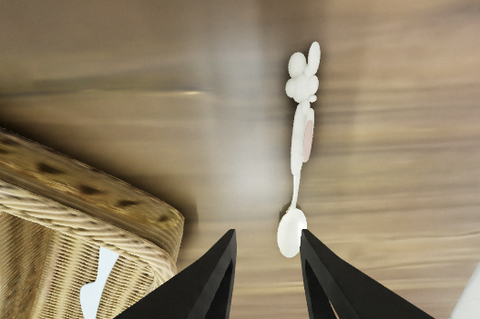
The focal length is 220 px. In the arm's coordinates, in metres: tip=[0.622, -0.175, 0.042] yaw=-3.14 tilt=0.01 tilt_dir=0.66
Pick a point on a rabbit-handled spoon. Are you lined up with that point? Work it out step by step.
Rabbit-handled spoon: pixel (290, 242)
Spot straight below the gripper: (267, 168)
Offset right in the picture ≈ 0.023 m
Offset up in the picture ≈ -0.080 m
Picture right, in the arm's axes = (cos(yaw), sin(yaw)) = (cos(-3.14), sin(-3.14)) = (-1.000, -0.002)
Picture up, in the arm's axes = (-sin(yaw), cos(yaw)) = (0.002, -1.000)
Move = offset right × picture right + offset up × picture up = 0.023 × (-1.000, -0.002) + (-0.080) × (0.002, -1.000) = (-0.023, 0.080) m
New position = tip + move = (0.622, -0.175) + (-0.023, 0.080) = (0.599, -0.095) m
Distance to move = √((-0.023)² + 0.080²) = 0.083 m
Lined up (within 0.02 m)? 0.083 ≥ 0.02, so no
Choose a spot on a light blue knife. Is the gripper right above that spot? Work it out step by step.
Light blue knife: pixel (86, 292)
Spot straight below the gripper: (267, 168)
Offset right in the picture ≈ -0.209 m
Offset up in the picture ≈ -0.154 m
Picture right, in the arm's axes = (cos(yaw), sin(yaw)) = (cos(-3.14), sin(-3.14)) = (-1.000, -0.002)
Picture up, in the arm's axes = (-sin(yaw), cos(yaw)) = (0.002, -1.000)
Move = offset right × picture right + offset up × picture up = -0.209 × (-1.000, -0.002) + (-0.154) × (0.002, -1.000) = (0.209, 0.154) m
New position = tip + move = (0.622, -0.175) + (0.209, 0.154) = (0.831, -0.021) m
Distance to move = √(0.209² + 0.154²) = 0.260 m
Lined up (within 0.02 m)? 0.260 ≥ 0.02, so no
